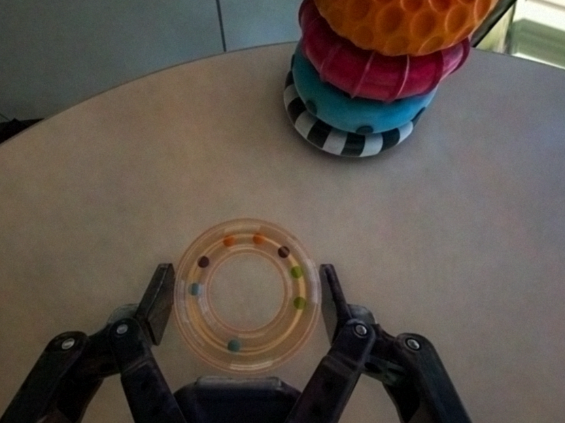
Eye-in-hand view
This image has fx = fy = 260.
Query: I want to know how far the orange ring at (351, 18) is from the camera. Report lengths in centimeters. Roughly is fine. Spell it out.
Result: Twelve centimetres
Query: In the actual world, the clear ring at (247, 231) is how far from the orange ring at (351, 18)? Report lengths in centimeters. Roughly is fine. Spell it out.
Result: Eleven centimetres
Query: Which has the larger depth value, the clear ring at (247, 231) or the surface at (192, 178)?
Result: The surface at (192, 178)
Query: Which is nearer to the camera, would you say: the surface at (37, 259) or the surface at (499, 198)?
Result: The surface at (37, 259)
